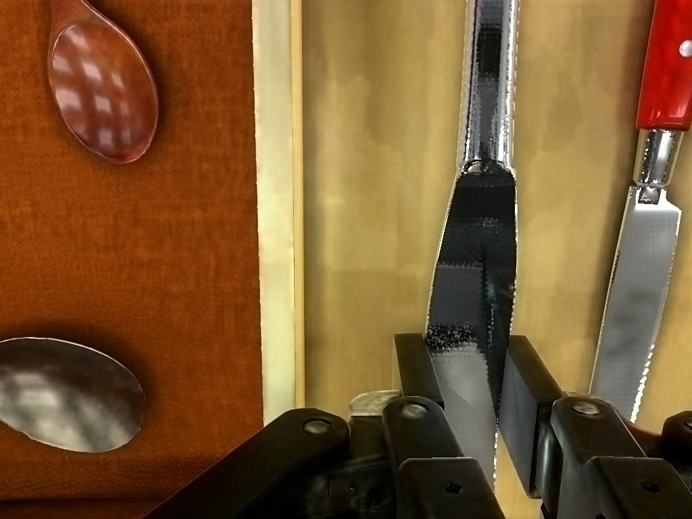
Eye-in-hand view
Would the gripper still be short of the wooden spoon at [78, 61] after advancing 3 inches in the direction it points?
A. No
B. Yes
B.

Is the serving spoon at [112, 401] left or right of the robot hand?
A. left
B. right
A.

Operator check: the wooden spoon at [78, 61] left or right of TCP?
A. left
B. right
A.

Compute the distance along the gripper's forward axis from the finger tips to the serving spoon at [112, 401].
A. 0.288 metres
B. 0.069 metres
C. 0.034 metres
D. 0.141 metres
D.

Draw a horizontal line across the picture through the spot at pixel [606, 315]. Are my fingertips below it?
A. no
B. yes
B.

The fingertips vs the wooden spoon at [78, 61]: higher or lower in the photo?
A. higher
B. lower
B.

